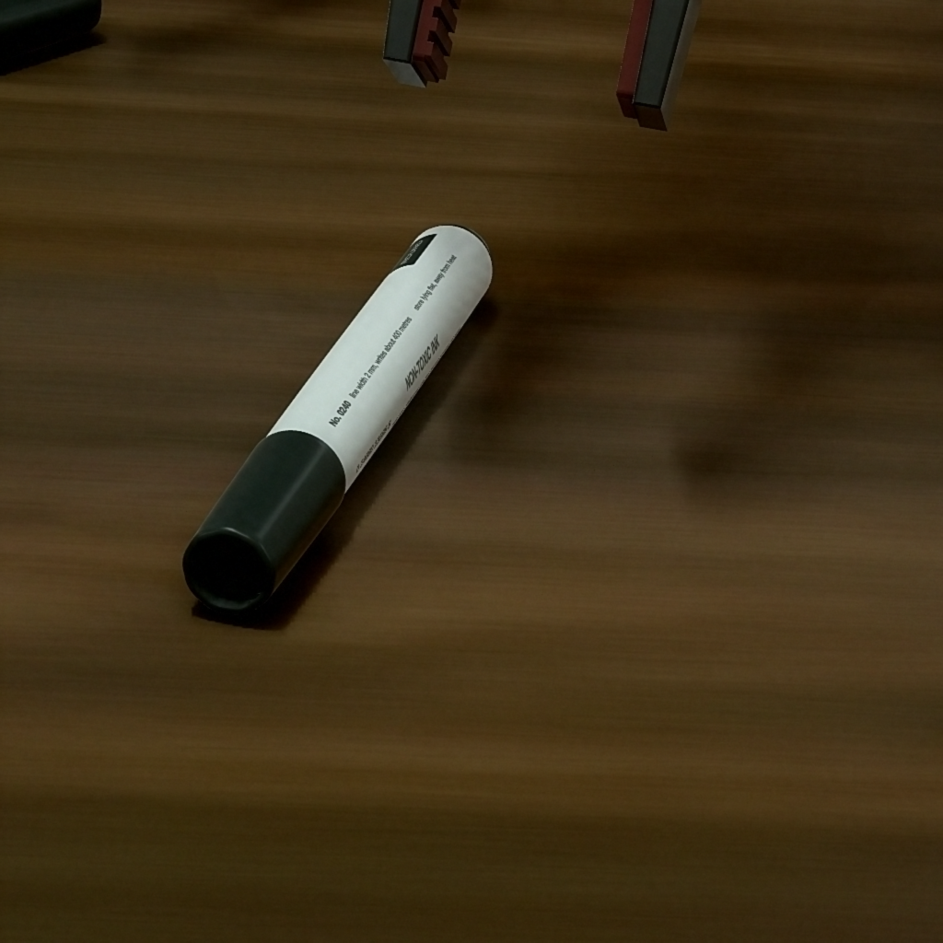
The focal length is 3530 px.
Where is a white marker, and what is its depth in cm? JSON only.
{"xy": [357, 420], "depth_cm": 59.0}
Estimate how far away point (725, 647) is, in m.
0.560
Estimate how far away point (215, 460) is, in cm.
60.4
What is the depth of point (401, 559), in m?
0.577
